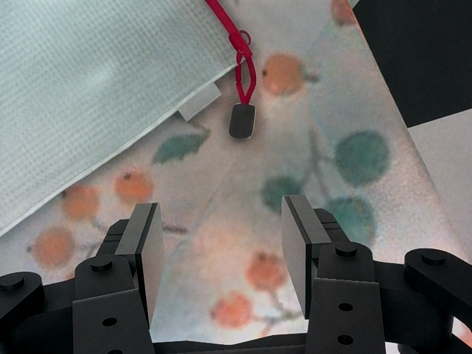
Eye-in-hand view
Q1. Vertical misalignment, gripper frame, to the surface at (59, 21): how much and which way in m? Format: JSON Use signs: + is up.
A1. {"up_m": 0.061}

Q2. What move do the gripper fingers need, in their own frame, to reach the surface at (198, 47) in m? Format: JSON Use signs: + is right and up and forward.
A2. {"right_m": -0.009, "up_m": 0.047, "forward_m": 0.128}

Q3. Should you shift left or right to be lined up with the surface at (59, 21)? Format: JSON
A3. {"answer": "left"}

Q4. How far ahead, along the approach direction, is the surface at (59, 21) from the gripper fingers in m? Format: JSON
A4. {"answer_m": 0.135}

